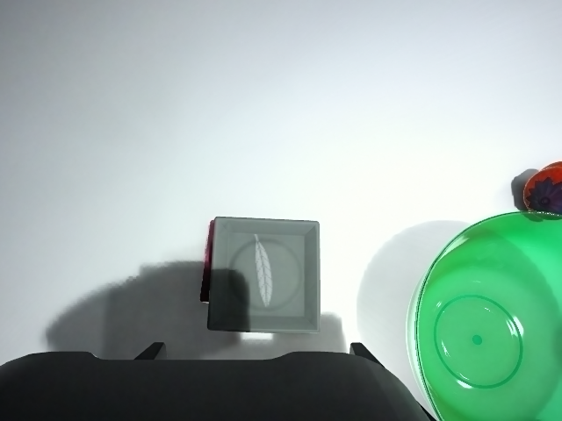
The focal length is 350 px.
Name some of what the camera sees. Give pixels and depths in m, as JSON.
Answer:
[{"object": "gray block", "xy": [247, 266], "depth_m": 0.176}]

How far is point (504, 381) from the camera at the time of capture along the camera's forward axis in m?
0.26

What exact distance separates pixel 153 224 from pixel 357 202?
0.565 ft

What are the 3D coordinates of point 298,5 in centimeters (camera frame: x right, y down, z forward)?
(1.7, -20.9, 35.9)

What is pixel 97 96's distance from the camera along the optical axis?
0.33 metres

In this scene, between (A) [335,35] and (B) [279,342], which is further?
(A) [335,35]

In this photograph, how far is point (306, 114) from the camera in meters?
0.32

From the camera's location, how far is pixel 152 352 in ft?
0.42

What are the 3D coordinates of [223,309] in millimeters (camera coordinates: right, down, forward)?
(-28, 48, 172)

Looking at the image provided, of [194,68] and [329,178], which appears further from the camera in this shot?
[194,68]

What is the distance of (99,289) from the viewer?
0.909 ft

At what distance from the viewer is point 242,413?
0.081ft

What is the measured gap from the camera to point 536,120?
1.058ft

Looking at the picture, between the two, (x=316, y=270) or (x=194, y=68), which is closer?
(x=316, y=270)

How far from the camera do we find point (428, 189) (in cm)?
30.3

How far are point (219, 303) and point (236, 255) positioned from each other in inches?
0.97

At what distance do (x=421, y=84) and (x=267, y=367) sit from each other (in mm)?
356

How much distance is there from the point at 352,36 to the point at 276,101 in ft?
0.35
